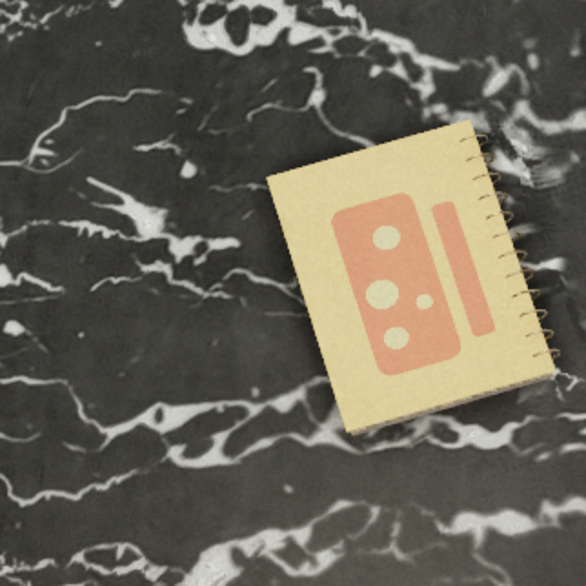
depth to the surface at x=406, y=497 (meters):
0.945
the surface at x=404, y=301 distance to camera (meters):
0.952
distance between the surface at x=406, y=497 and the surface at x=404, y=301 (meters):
0.074
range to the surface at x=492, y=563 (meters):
0.937
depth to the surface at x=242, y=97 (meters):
0.987
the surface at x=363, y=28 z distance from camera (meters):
0.992
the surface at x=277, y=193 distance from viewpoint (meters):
0.966
